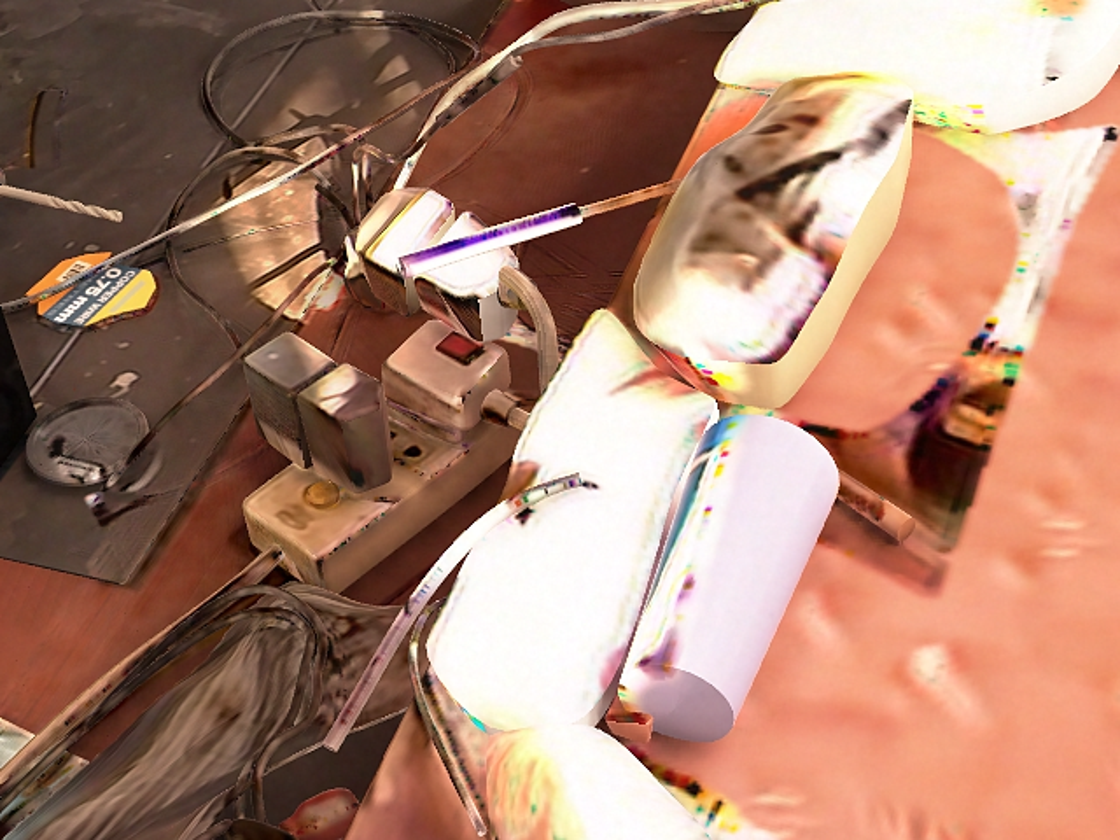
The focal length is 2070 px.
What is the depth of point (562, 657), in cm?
55.6
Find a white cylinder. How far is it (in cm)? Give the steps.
Position in the image: (772, 475)
Endpoints: (677, 738), (783, 420)
Size in the image = √((783 - 677)² + (738 - 420)²) = 335 px
Physical size ≈ 9.3 cm
Depth = focal length × physical size / size in the image = 2070 × 9.3 / 335 = 57.5 cm
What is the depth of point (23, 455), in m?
0.946
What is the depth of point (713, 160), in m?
0.680
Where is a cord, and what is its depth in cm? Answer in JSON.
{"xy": [294, 18], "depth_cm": 117.5}
